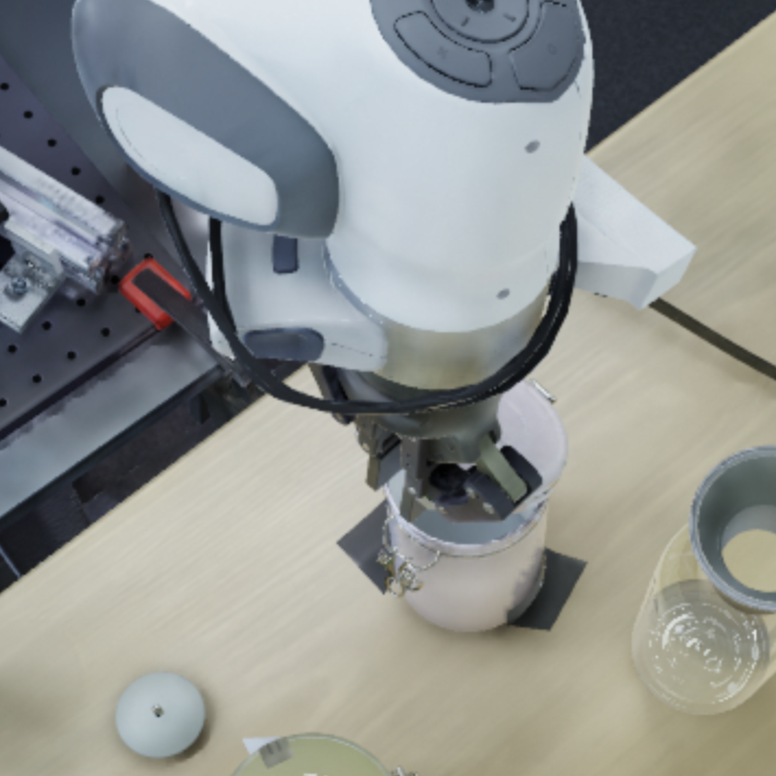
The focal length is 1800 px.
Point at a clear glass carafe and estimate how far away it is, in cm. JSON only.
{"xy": [704, 639], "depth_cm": 92.0}
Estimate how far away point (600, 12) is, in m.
2.10
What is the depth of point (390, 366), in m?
0.69
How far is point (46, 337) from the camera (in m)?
1.11
